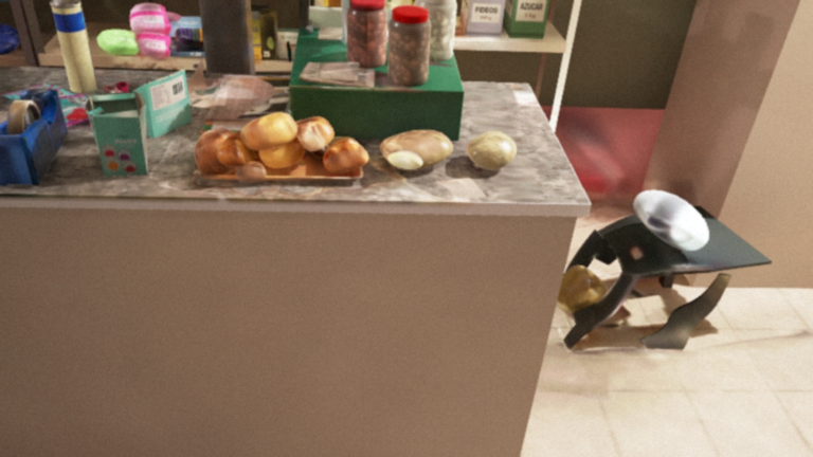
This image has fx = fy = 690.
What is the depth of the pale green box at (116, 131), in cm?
134.7
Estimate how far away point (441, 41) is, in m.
1.542
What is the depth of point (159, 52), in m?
2.447
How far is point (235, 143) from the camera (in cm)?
131.1
